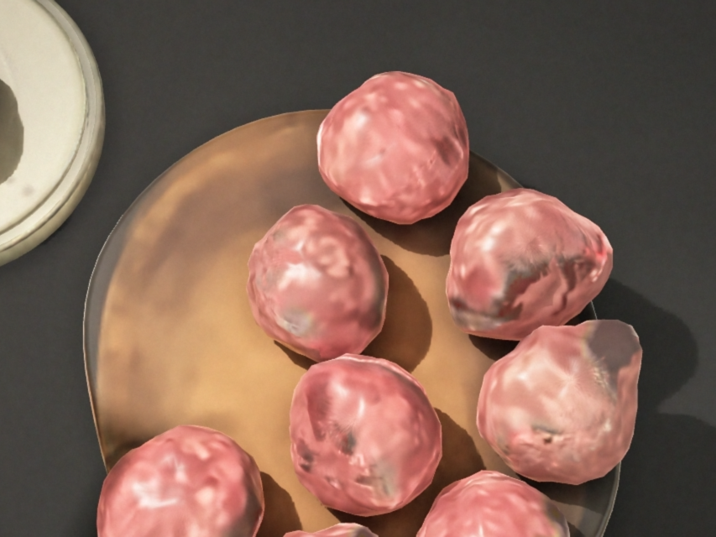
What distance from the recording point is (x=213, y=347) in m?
0.938

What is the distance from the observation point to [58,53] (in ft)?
3.239

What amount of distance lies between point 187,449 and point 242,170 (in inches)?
5.87

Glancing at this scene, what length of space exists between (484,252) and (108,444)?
18.2 cm

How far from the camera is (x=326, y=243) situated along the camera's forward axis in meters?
0.900

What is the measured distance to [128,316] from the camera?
943 mm

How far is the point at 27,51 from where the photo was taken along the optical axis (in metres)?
0.988

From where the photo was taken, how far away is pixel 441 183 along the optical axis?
92.9 centimetres

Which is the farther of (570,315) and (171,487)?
(570,315)

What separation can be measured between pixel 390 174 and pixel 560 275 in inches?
3.30

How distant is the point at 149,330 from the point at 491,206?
159 millimetres

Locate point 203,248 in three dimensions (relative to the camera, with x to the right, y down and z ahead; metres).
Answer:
(-0.068, -0.009, 0.953)

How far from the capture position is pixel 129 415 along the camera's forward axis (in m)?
0.928

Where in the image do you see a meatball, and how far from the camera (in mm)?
[526,284], 897 mm

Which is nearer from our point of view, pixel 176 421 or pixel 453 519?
pixel 453 519

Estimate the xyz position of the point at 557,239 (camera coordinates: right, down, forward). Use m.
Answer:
(0.083, -0.012, 0.902)

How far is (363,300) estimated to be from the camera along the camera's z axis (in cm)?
90.4
